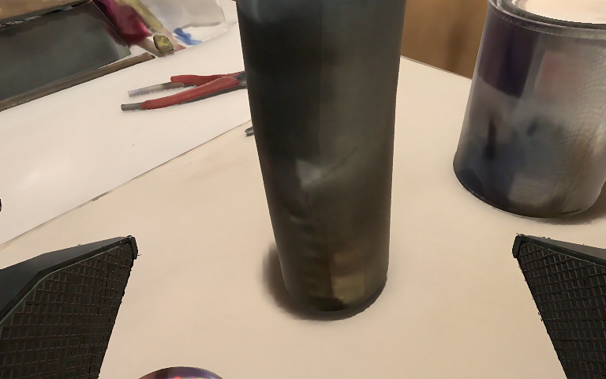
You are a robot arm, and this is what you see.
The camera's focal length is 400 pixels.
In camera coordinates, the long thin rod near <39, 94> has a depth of 50.8 cm.
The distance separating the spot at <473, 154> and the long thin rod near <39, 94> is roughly 52.2 cm.
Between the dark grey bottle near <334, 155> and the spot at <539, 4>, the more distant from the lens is the spot at <539, 4>.
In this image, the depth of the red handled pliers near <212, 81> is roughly 47.5 cm.
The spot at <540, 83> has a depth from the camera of 23.1 cm.
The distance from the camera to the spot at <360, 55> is 15.0 cm.
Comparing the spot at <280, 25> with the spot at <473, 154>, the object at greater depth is the spot at <473, 154>.
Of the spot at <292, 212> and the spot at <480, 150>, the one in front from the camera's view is the spot at <292, 212>.
